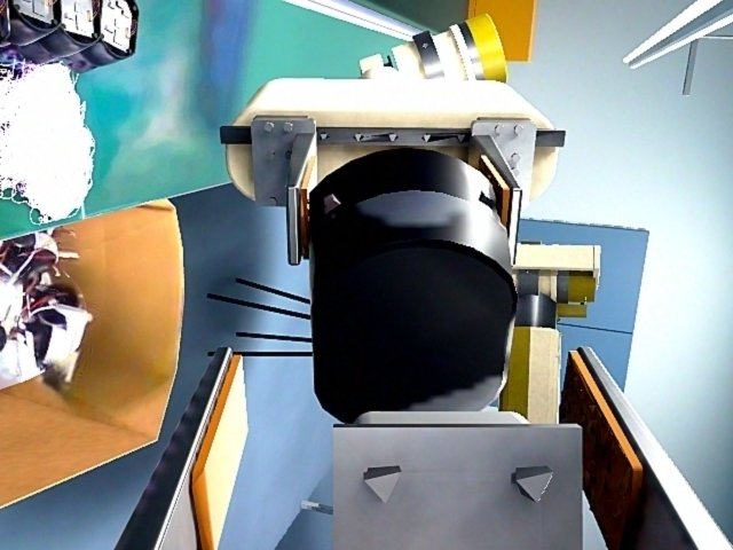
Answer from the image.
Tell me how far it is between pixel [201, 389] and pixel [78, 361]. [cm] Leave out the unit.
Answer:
180
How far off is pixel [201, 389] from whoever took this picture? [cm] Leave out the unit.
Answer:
16
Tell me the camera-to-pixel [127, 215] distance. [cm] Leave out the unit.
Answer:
167
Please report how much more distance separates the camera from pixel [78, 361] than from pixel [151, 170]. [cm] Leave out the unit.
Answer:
73
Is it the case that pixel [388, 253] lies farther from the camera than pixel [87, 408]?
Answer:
Nope.
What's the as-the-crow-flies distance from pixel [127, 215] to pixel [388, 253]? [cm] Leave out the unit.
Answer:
159
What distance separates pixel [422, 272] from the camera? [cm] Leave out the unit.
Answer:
20
